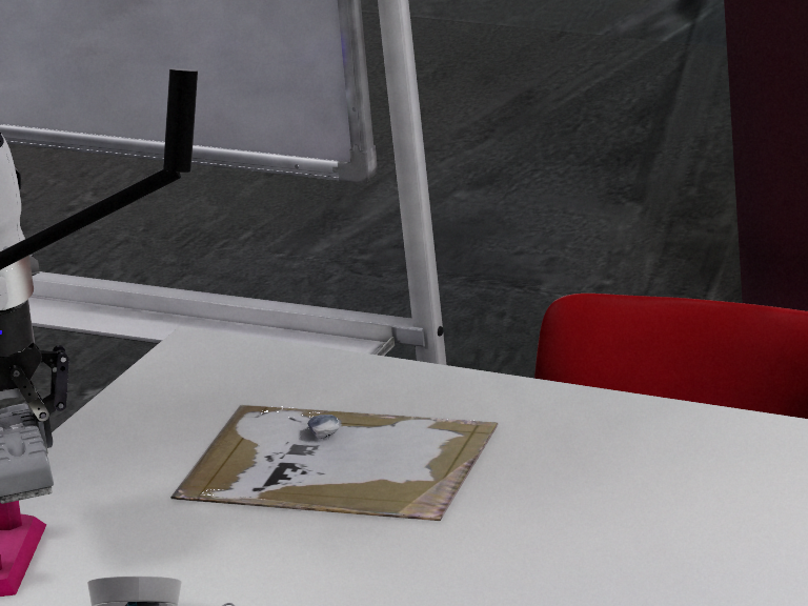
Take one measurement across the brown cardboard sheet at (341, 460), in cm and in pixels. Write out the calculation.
Actual size ≈ 29.2 cm
Opposite edges: (205, 450), (470, 471)
Size in the image = √((470 - 205)² + (471 - 450)²) = 266 px
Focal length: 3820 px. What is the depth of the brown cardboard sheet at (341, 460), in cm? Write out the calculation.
Depth = focal length · actual size / size in the image = 3820 · 29.2 / 266 = 419.3 cm
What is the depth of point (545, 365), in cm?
424.0
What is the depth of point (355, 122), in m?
4.25
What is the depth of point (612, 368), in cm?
422.3
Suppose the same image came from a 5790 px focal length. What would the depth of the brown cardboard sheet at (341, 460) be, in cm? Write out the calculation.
Depth = focal length · actual size / size in the image = 5790 · 29.2 / 266 = 635.6 cm
